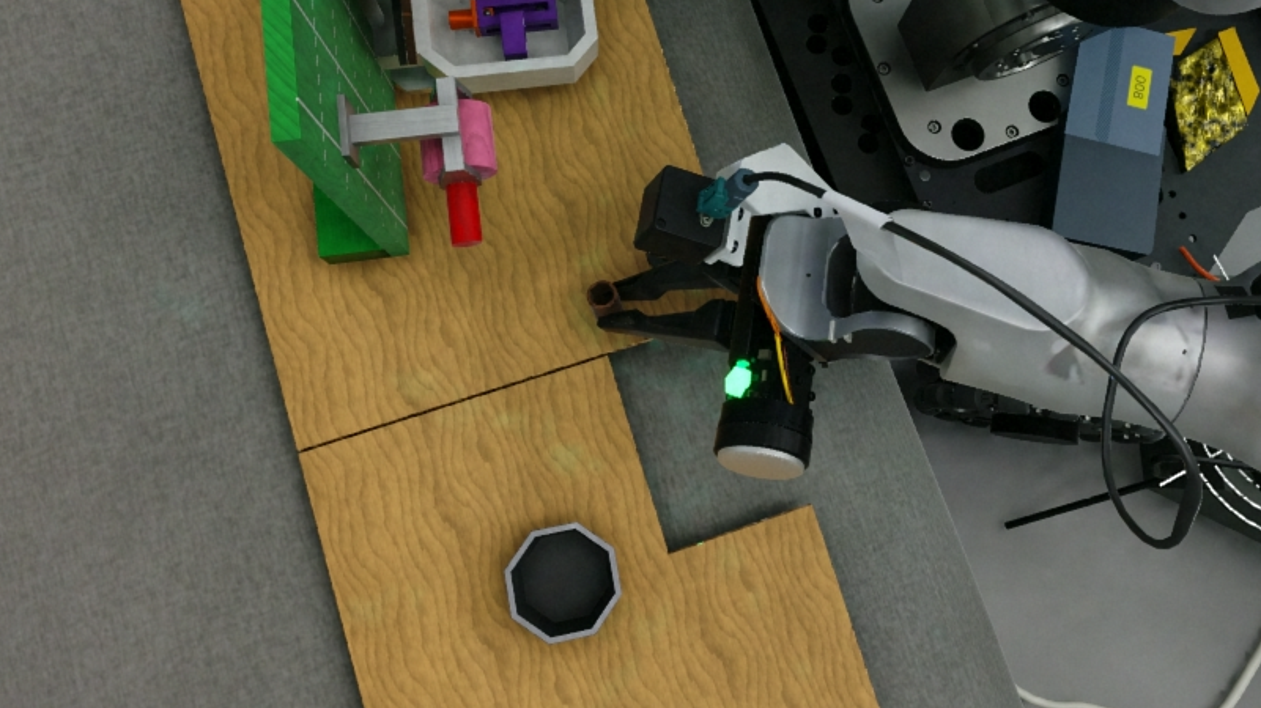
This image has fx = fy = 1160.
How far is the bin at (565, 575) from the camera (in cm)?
54.0
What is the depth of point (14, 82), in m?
0.639
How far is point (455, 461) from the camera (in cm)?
60.3
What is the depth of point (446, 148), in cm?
48.4
